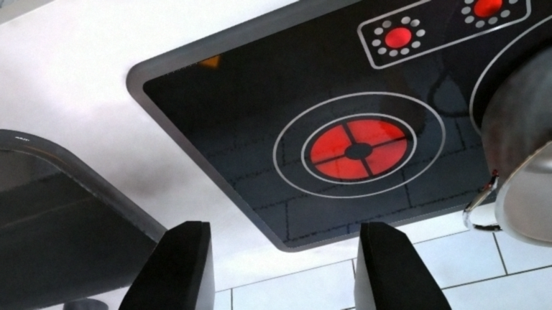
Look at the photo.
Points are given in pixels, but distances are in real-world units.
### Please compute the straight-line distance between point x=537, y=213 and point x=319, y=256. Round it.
16 cm

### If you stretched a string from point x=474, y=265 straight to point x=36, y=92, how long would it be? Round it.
28 cm

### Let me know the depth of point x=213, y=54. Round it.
23 cm

